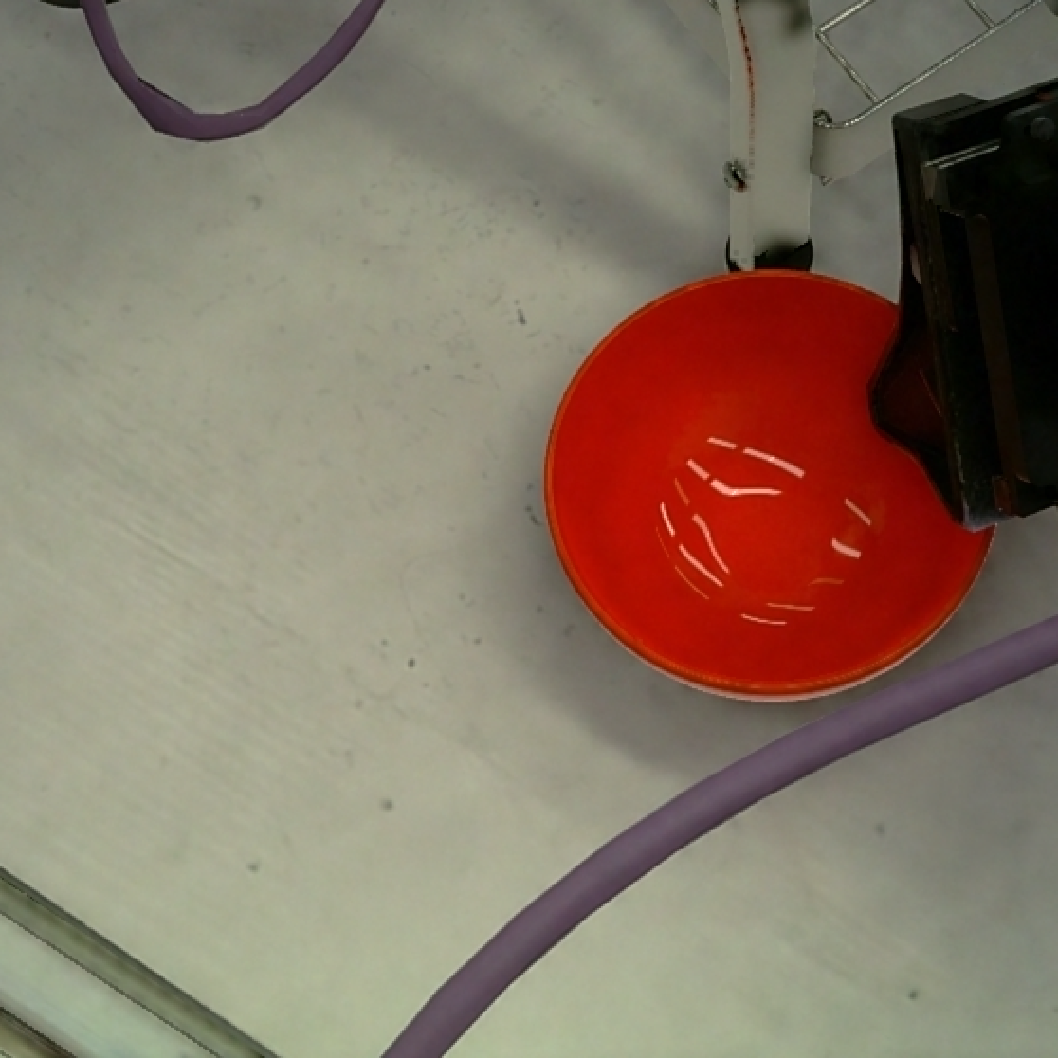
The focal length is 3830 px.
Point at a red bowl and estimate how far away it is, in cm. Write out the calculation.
Pixel: (782, 594)
Endpoints: (664, 293), (845, 690)
Size in the image = sqrt((845 - 664)**2 + (690 - 293)**2) = 436 px
Actual size ~ 11.5 cm
Depth = focal length * actual size / size in the image = 3830 * 11.5 / 436 = 101.0 cm
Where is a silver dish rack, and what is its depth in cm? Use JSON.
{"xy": [747, 12], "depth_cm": 90.1}
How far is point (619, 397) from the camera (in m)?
0.985
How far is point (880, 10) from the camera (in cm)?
106.4
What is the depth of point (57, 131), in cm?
106.7
